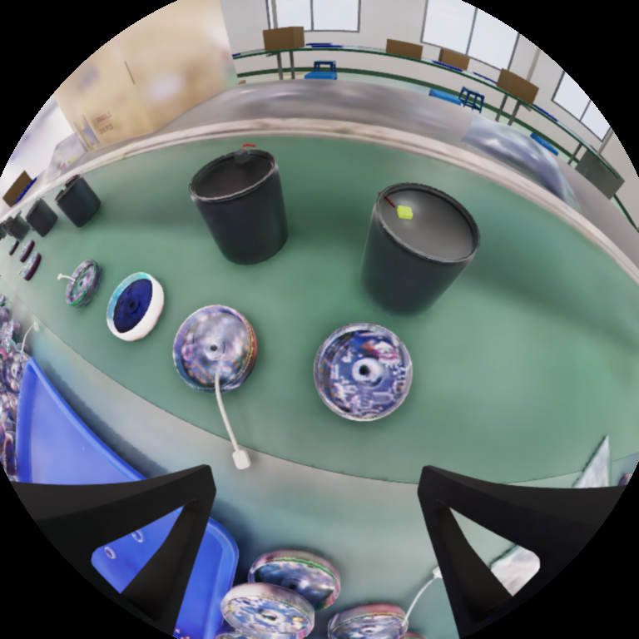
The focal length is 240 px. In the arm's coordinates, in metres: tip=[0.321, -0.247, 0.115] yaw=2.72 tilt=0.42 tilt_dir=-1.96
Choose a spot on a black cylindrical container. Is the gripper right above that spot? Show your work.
Black cylindrical container: at (436, 252)
Going straight down, the gripper lands at: (319, 455)
Offset right in the picture ≈ 0.062 m
Offset up in the picture ≈ 0.103 m
Picture right, in the arm's axes = (cos(yaw), sin(yaw)) = (cos(2.72), sin(2.72)) = (-0.912, 0.409)
Picture up, in the arm's axes = (-sin(yaw), cos(yaw)) = (-0.409, -0.912)
Move = offset right · picture right + offset up · picture up = 0.062 · (-0.912, 0.409) + 0.103 · (-0.409, -0.912) = (-0.099, -0.069) m
New position = tip + move = (0.321, -0.247) + (-0.099, -0.069) = (0.222, -0.316) m
Length of the move = √((-0.099)² + (-0.069)²) = 0.121 m
Lined up (within 0.02 m)? 0.121 ≥ 0.02, so no
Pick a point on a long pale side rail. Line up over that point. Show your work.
Long pale side rail: at (471, 161)
Going straight down, the gripper lands at: (319, 455)
Offset right in the picture ≈ 0.239 m
Offset up in the picture ≈ 0.357 m
Picture right, in the arm's axes = (cos(yaw), sin(yaw)) = (cos(2.72), sin(2.72)) = (-0.912, 0.409)
Picture up, in the arm's axes = (-sin(yaw), cos(yaw)) = (-0.409, -0.912)
Move = offset right · picture right + offset up · picture up = 0.239 · (-0.912, 0.409) + 0.357 · (-0.409, -0.912) = (-0.364, -0.228) m
New position = tip + move = (0.321, -0.247) + (-0.364, -0.228) = (-0.043, -0.475) m
Length of the move = √((-0.364)² + (-0.228)²) = 0.430 m
Lined up to begin with (within 0.02 m)? 0.430 ≥ 0.02, so no
